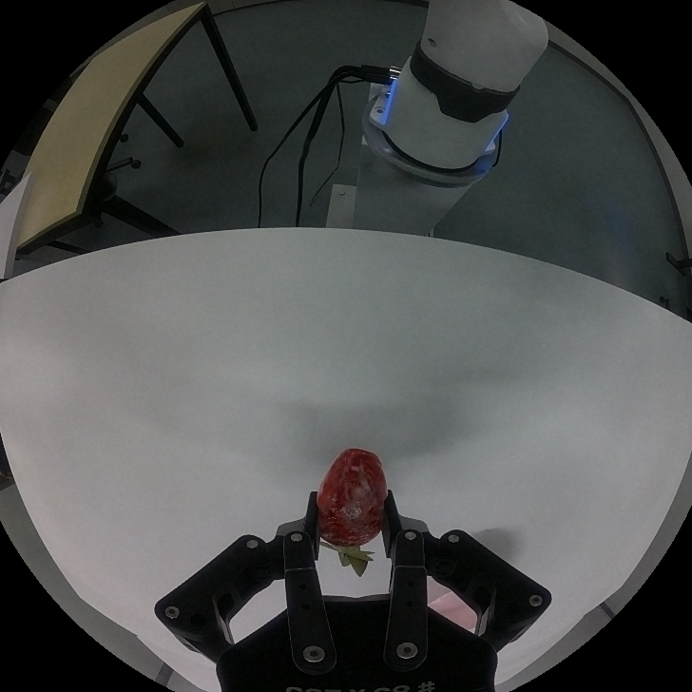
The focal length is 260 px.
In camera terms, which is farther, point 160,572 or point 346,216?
point 346,216

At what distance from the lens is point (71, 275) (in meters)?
0.159

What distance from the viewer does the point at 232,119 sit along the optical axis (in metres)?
0.861

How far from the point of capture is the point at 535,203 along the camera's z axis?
912 millimetres

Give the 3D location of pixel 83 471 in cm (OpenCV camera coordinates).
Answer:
(-30.0, 14.5, 17.0)

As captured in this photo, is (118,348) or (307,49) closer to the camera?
(118,348)

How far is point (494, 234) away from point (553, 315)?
0.977 m

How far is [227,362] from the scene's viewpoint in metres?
0.167

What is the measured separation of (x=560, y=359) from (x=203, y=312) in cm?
28.2

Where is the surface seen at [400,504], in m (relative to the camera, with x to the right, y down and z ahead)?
(0.042, 0.121, 0.175)

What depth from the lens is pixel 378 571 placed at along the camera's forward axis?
17.9cm

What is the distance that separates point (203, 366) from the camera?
16.7cm

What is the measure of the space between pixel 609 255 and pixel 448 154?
1.602m

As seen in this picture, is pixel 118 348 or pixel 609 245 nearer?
pixel 118 348

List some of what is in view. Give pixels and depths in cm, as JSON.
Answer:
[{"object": "red strawberry", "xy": [365, 486], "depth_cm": 12.0}]

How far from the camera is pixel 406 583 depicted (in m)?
0.062

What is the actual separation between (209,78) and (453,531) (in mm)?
2014

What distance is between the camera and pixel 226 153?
874 mm
